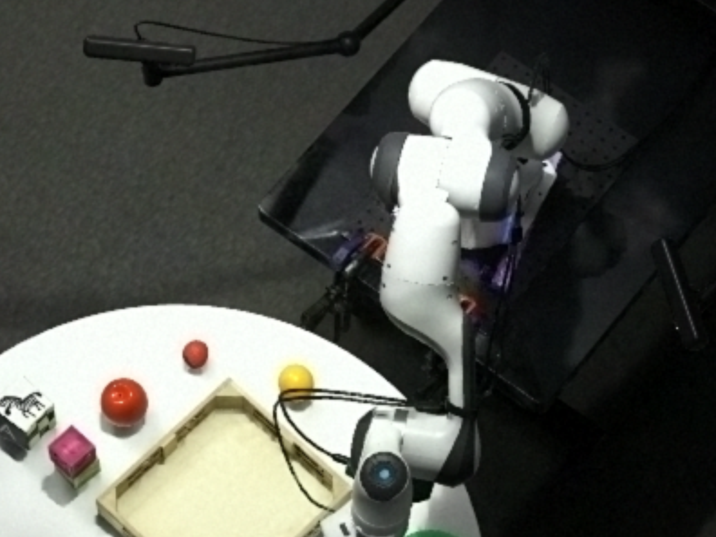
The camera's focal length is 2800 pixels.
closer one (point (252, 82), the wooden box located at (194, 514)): wooden box located at (194, 514)
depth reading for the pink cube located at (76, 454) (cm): 442
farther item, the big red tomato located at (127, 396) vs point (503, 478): point (503, 478)
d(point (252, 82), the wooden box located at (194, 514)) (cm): 147
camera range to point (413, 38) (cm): 486
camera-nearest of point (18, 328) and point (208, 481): point (208, 481)
